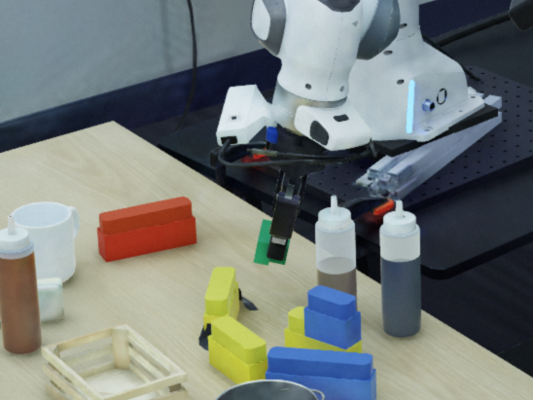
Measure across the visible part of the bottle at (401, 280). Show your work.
Actual span ~ 4.8 cm
Edges: (381, 281), (420, 280)
Span in the image = sqrt((420 - 381)**2 + (281 - 280)**2) = 39 px
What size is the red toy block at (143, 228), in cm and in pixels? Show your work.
Actual span ~ 13.1 cm
Edges: (98, 238), (195, 218)
Span in the image = sqrt((195 - 98)**2 + (238 - 218)**2) = 99 px
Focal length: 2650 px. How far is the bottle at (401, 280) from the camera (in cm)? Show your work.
Depth = focal length * actual span / span in the image = 2650 * 4.8 / 39 = 326.2 cm
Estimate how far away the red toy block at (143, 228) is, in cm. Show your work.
Depth = focal length * actual span / span in the image = 2650 * 13.1 / 99 = 350.7 cm
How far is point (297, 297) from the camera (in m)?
3.357
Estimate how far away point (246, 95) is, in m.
3.251
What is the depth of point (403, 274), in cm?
320.8
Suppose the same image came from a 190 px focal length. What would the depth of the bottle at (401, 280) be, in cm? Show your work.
Depth = focal length * actual span / span in the image = 190 * 4.8 / 39 = 23.4 cm
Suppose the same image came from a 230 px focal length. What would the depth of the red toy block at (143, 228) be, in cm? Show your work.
Depth = focal length * actual span / span in the image = 230 * 13.1 / 99 = 30.4 cm
